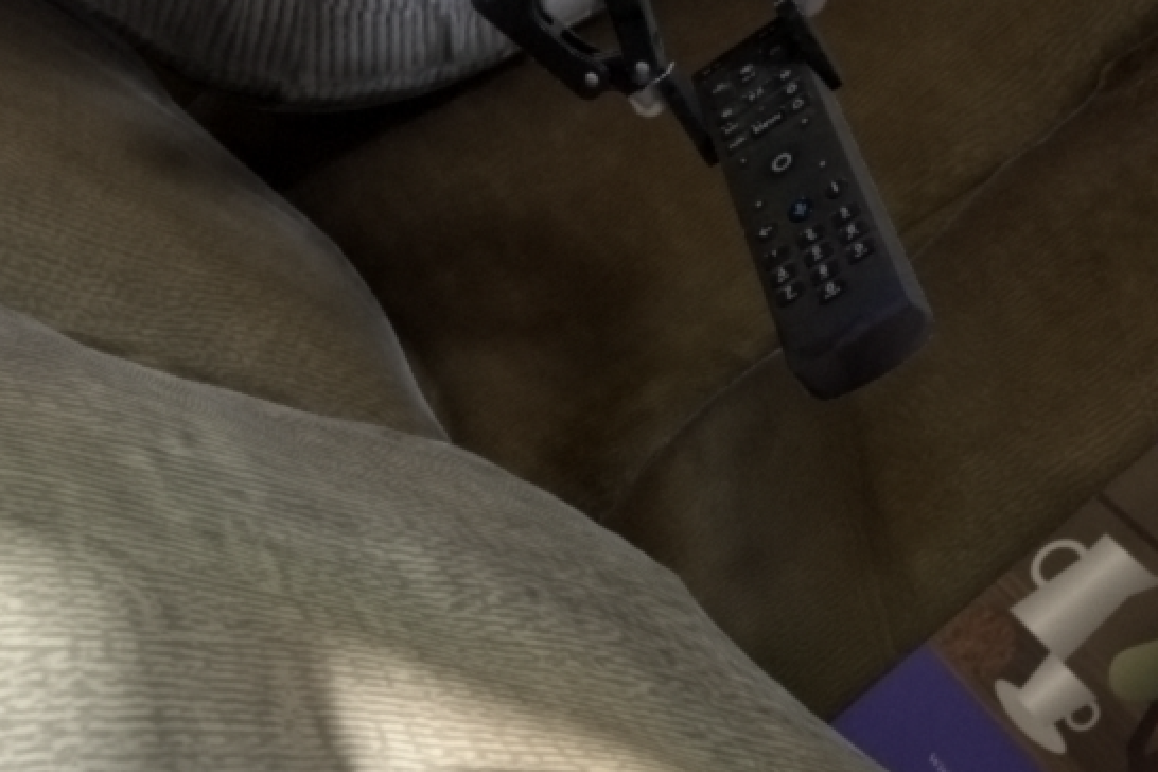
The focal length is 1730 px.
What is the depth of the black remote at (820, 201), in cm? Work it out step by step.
Real span ≈ 4.7 cm
Opposite edges: (744, 236), (871, 179)
Apparent span = √((871 - 744)² + (236 - 179)²) = 139 px
Distance = focal length × real span / apparent span = 1730 × 4.7 / 139 = 58.5 cm
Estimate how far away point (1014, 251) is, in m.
0.685
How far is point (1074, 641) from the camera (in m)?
0.553
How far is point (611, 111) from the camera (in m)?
0.851
